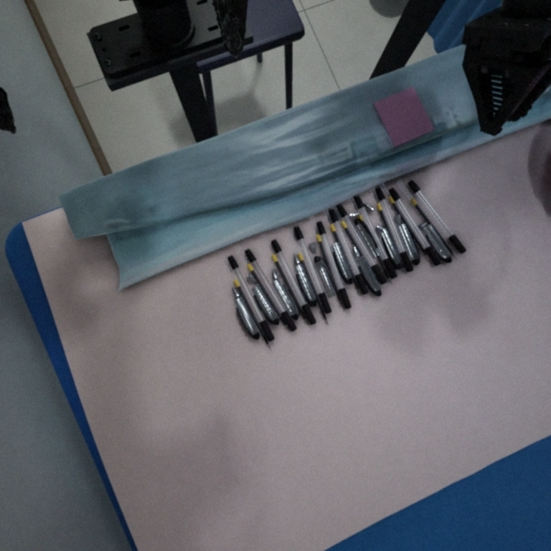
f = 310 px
From where this photo was taken, how far away is the pen cap at pixel (341, 265), in mm? Reply in plain English. -> It's roughly 418mm from the lens.
Compute the depth of the clear pen barrel at pixel (442, 222) in camera coordinates. Use mm. Reply in plain English. -> It's roughly 433mm from the lens.
How far apart are the light blue sheet at pixel (158, 206) and the pen cap at pixel (341, 265) in real space, point to point, in mm? Reply in plain English. -> Around 245mm, point to point.
How far are the clear pen barrel at pixel (442, 222) and the pink paper at pixel (396, 110) from each other, in mm? Reply in plain English. -> About 162mm apart.
I'd like the distance from the camera to the pink paper at pixel (396, 110). Use mm. Reply in plain English. -> Around 405mm.
What's the z-distance of the light blue sheet at pixel (158, 206) from the camera, in mm? Reply in plain English. -> About 379mm.
Which one is closer up, point (322, 57) or point (398, 112)? Reply in plain English. -> Point (398, 112) sits closer.
Guess how far point (438, 1) is from the lens. Use mm. Reply in plain English. -> Roughly 546mm.
